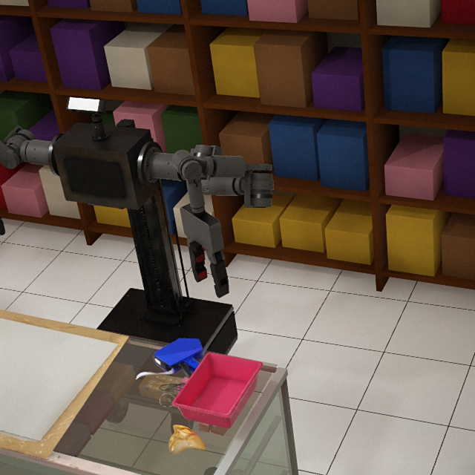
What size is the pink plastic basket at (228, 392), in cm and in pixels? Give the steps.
Real size ≈ 24.5 cm
Opposite edges: (197, 421), (237, 357)
Size in the image = √((237 - 197)² + (421 - 357)²) = 75 px
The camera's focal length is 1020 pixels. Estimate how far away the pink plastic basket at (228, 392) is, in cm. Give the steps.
Depth = focal length · real size / size in the image = 1020 · 24.5 / 75 = 333.2 cm
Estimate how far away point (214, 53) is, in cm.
481.2
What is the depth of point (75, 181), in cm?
378.7
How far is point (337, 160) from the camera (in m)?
4.792
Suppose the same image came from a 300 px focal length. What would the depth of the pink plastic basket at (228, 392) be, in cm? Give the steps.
Depth = focal length · real size / size in the image = 300 · 24.5 / 75 = 98.0 cm
